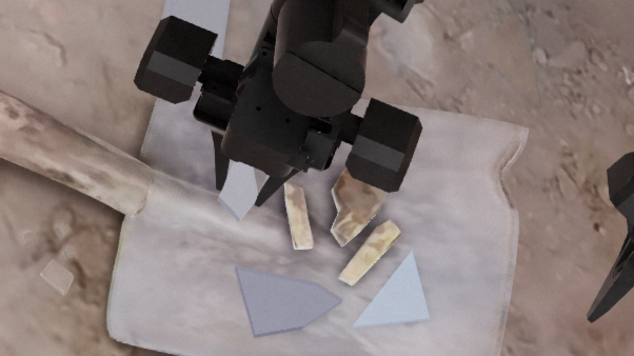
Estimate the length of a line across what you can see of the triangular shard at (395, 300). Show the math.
Actual size ~ 3.5 cm
Edge pixels: (381, 289), (421, 321)
Size in the image = sqrt((421 - 381)**2 + (321 - 289)**2) = 51 px
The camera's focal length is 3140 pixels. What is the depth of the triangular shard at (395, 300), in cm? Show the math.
Depth = focal length * actual size / size in the image = 3140 * 3.5 / 51 = 215.5 cm
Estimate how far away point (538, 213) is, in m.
2.335
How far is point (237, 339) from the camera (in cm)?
210.6
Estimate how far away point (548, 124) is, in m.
2.378
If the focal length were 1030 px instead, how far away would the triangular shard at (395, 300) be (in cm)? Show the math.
Depth = focal length * actual size / size in the image = 1030 * 3.5 / 51 = 70.7 cm
